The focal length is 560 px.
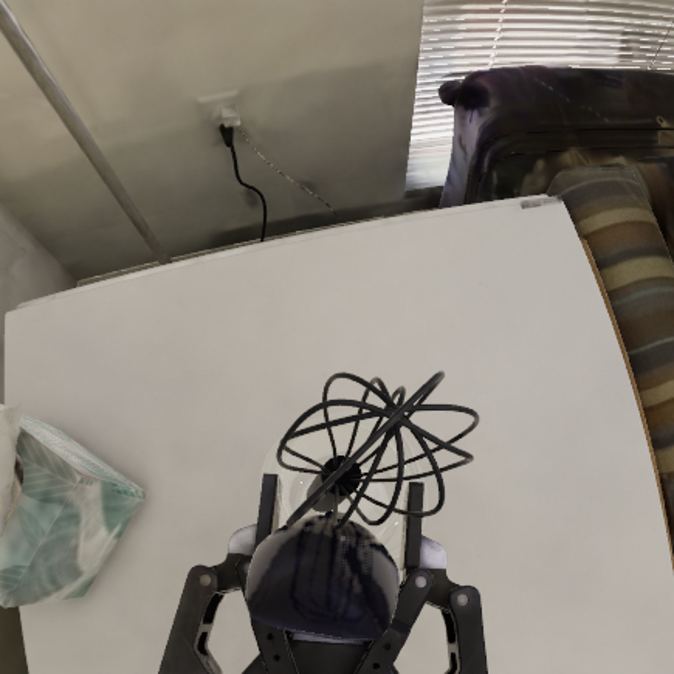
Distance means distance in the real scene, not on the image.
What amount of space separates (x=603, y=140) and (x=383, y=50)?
0.393 metres

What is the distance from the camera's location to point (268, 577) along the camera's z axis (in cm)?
16.2

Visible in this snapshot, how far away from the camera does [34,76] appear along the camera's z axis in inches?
14.98

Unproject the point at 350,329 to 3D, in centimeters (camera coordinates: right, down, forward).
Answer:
(1.2, -0.7, 50.2)

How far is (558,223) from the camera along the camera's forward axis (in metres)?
0.538

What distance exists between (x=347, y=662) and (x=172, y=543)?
0.280m

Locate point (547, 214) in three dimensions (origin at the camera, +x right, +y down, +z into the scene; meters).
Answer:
(0.217, -0.126, 0.542)

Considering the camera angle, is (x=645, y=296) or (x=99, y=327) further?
(x=645, y=296)

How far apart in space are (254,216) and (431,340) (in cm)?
74.4

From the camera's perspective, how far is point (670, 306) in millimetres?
557

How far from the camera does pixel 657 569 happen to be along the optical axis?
41.8 cm

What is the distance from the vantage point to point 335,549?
178 millimetres

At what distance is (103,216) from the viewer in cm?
102.1

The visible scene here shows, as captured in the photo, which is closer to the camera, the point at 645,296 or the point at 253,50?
the point at 645,296

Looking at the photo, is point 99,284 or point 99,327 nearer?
point 99,327

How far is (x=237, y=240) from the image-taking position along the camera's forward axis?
4.016 feet

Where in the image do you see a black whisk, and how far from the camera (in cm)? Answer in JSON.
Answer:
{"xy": [349, 471], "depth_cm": 27.8}

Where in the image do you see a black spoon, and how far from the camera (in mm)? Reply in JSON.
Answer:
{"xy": [312, 588], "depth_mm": 154}

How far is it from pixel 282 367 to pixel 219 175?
628mm
